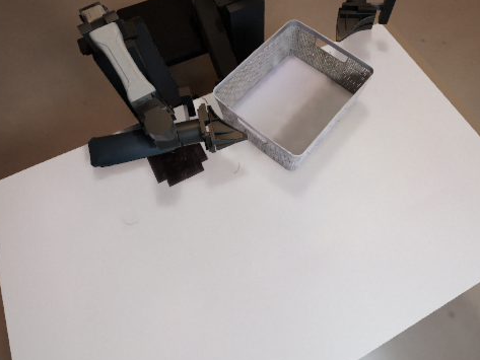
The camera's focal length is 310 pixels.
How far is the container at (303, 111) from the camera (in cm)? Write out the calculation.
True span ≈ 29.2 cm
Opposite edges: (251, 53), (335, 125)
Apparent span = √((335 - 251)² + (125 - 53)²) = 111 px
Distance from the camera = focal length × true span / apparent span = 310 × 29.2 / 111 = 81.5 cm
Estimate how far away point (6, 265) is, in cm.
73.2
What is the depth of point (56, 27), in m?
2.019
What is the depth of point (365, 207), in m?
0.784
